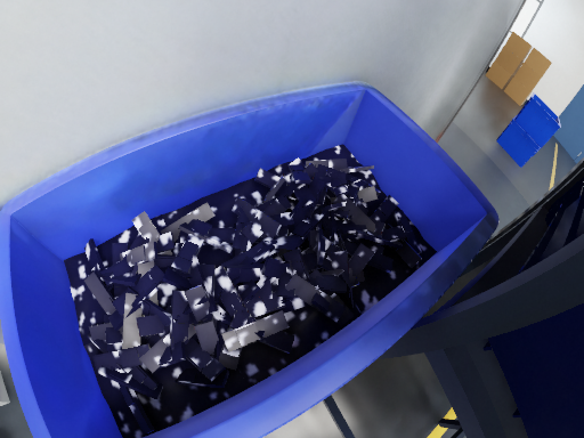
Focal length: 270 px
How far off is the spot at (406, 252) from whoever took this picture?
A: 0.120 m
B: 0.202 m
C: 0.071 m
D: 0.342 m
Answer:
D
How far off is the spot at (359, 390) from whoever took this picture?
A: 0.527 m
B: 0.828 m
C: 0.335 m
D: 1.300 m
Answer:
B
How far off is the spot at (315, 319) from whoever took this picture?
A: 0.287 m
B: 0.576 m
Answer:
A
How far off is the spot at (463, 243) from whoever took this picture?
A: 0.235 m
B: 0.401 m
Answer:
A
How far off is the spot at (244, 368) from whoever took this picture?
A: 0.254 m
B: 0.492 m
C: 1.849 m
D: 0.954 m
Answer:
A
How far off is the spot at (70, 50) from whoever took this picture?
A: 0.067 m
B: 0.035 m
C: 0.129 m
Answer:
C
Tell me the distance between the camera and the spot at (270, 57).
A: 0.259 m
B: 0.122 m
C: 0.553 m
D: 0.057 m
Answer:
A
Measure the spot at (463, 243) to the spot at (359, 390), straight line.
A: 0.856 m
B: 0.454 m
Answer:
A
